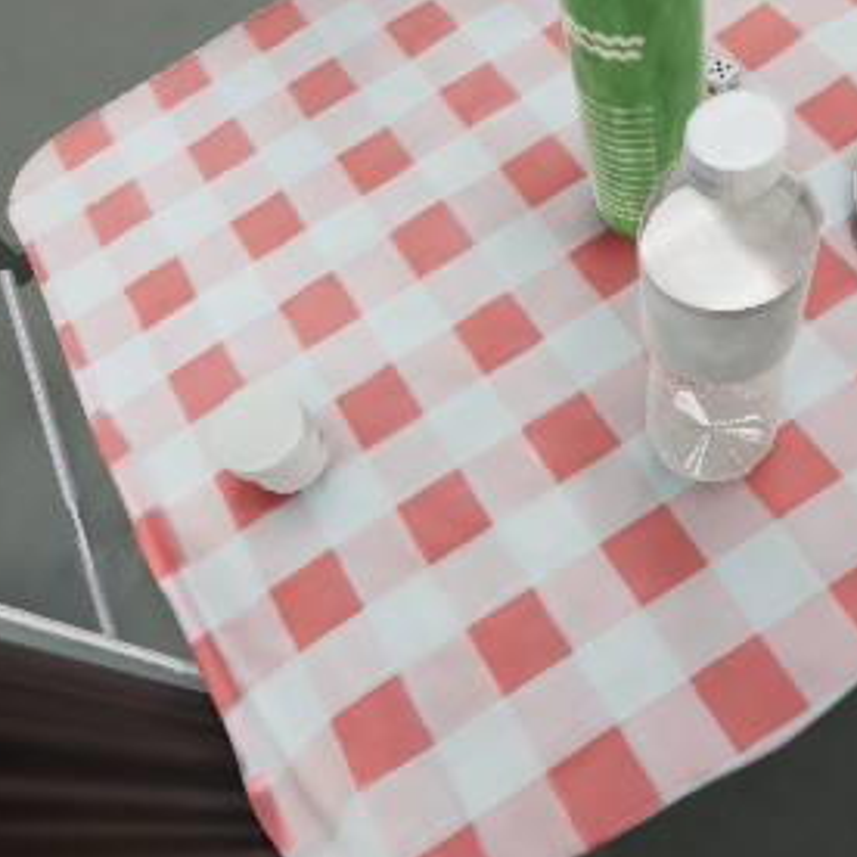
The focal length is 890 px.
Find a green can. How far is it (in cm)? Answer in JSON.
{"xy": [662, 69], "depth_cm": 40.2}
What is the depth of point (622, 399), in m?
0.484
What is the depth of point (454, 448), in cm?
49.0
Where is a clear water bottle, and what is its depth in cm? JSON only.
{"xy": [709, 268], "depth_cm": 29.8}
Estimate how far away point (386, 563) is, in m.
0.471
